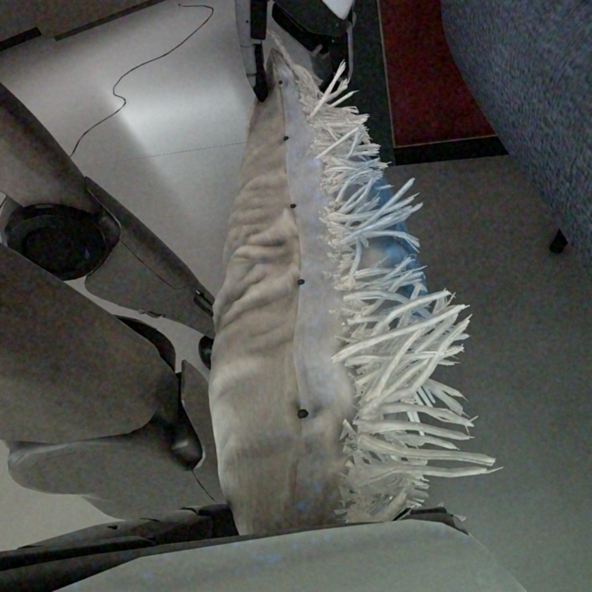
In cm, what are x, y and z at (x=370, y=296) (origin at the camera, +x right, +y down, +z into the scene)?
(3.6, 0.0, 17.1)

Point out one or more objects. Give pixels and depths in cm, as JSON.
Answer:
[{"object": "fringed pillow", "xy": [322, 433], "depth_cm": 12.6}]

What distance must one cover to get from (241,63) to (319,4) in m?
1.386

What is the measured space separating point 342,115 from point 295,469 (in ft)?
0.933

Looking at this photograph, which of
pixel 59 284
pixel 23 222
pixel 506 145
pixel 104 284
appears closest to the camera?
pixel 59 284

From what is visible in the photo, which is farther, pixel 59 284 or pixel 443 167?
pixel 443 167

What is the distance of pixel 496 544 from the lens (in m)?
0.397

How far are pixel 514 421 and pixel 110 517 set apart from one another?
1.997 feet

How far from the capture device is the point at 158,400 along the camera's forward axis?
0.668ft

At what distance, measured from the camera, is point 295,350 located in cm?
15.9

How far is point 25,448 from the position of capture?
0.177m

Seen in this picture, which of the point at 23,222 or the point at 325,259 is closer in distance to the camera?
the point at 325,259

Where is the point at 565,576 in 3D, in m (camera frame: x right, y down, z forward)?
(0.279, 0.290, 0.367)

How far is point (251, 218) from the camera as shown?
0.263 metres

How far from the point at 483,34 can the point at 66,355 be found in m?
0.370

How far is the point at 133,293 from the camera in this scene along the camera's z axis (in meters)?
0.455

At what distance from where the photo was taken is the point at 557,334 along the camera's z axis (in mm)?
498

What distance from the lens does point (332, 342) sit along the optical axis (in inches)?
6.17
